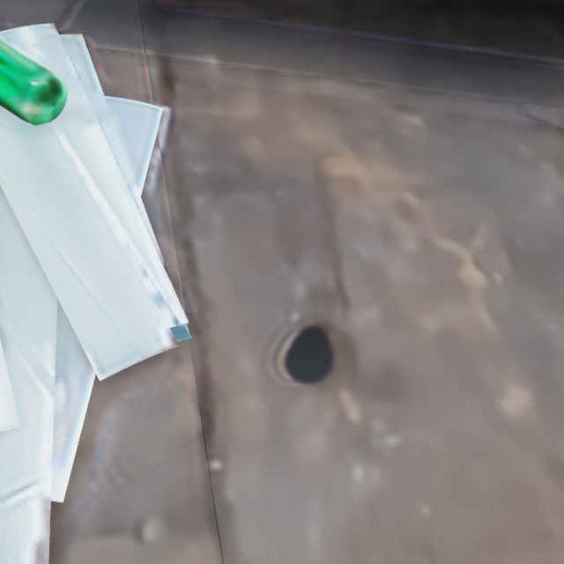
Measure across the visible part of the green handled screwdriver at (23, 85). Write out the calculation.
True size ≈ 1.9 cm
Endpoints: (8, 110), (39, 61)
Apparent size = sqrt((39 - 8)^2 + (110 - 61)^2) = 58 px
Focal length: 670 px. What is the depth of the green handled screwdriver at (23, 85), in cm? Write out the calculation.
Depth = focal length * true size / apparent size = 670 * 1.9 / 58 = 21.9 cm
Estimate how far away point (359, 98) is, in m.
0.274
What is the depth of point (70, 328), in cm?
19.4
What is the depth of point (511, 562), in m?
0.183
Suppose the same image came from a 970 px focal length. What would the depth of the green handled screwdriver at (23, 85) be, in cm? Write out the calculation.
Depth = focal length * true size / apparent size = 970 * 1.9 / 58 = 31.8 cm
